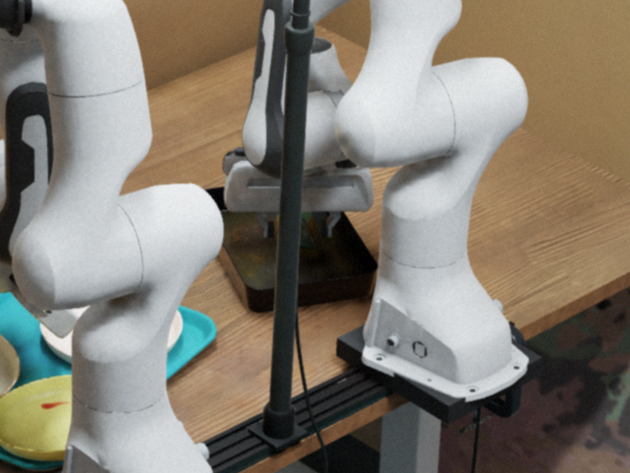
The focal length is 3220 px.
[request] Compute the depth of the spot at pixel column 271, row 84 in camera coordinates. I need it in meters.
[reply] 4.11 meters
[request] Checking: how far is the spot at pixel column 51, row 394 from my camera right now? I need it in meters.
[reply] 4.06 meters
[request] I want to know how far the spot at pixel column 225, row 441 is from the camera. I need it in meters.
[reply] 3.98 meters
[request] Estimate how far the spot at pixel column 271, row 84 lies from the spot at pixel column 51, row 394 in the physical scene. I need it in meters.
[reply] 0.48 meters
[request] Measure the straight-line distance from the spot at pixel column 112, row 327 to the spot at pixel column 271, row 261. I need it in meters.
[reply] 0.68 meters
